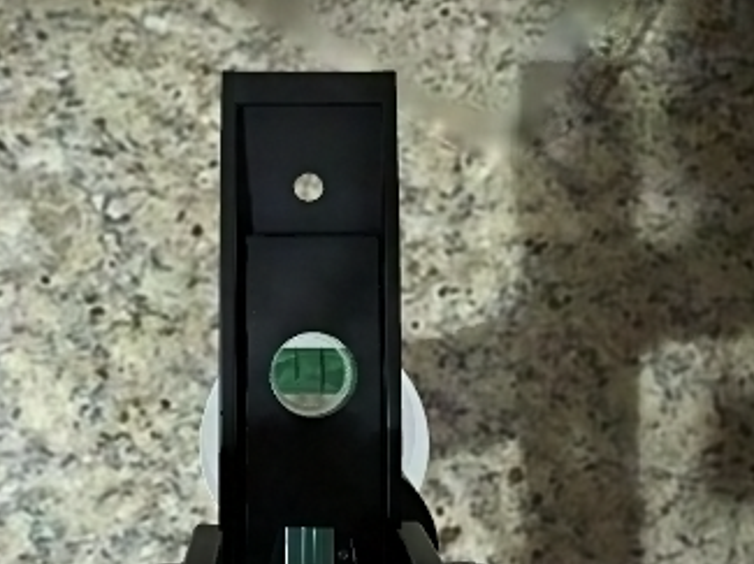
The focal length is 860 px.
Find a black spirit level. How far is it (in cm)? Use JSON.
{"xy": [267, 437], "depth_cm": 18.6}
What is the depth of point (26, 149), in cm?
40.2
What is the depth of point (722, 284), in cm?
40.5
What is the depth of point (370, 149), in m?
0.194
